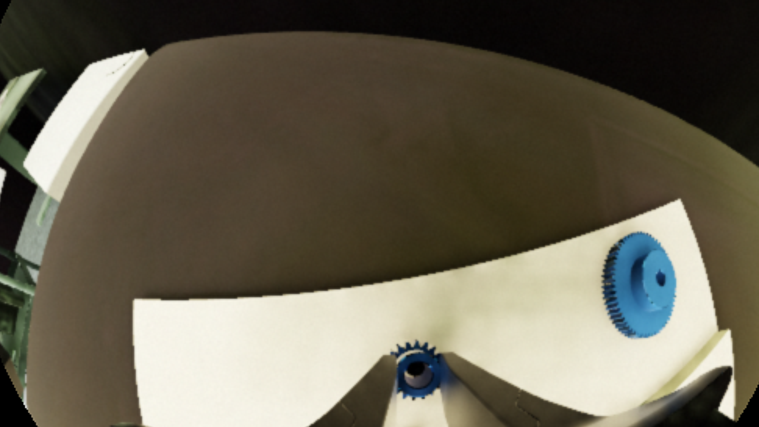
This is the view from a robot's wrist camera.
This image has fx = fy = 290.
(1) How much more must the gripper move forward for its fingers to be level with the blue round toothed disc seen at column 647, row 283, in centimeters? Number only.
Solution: 1.7
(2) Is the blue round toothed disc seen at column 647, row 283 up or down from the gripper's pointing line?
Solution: up
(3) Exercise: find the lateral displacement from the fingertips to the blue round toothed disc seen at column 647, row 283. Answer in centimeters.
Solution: 12.5 right
